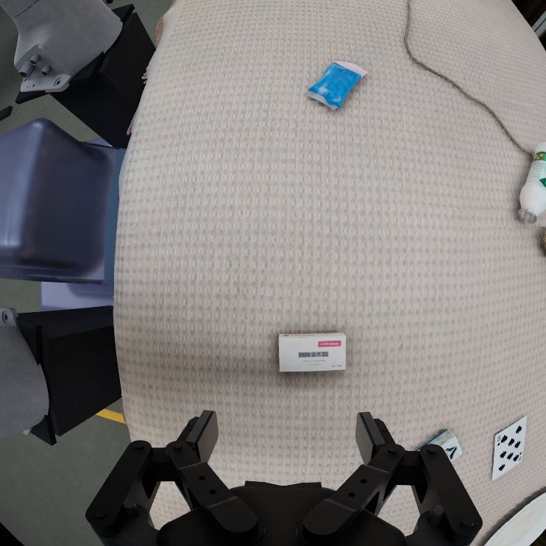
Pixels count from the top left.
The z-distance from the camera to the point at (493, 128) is 23.2cm.
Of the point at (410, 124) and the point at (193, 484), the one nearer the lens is the point at (193, 484).
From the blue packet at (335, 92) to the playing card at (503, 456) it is 48.2cm.
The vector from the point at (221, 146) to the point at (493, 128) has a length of 32.5cm.
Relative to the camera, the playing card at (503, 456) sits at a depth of 21.7cm.
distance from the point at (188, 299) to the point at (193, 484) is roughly 18.0cm
